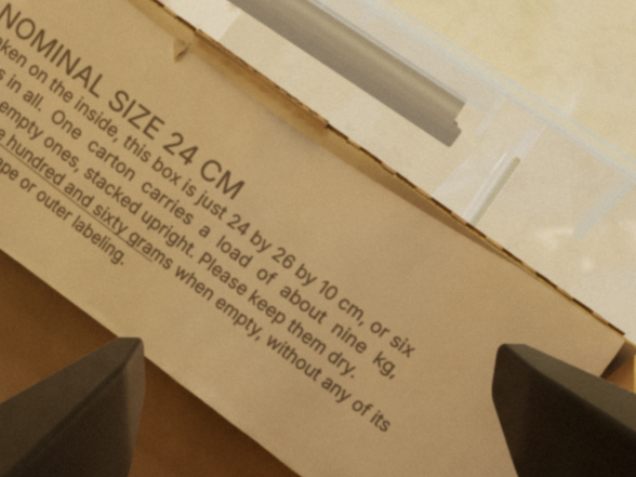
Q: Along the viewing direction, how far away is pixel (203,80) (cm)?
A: 20.3 cm
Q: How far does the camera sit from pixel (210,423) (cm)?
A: 24.6 cm
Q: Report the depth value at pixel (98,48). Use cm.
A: 20.3 cm
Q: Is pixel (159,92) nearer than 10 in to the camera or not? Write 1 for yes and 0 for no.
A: 1
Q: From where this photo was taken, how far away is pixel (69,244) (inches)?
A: 8.1 in
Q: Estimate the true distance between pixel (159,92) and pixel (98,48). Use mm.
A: 24 mm
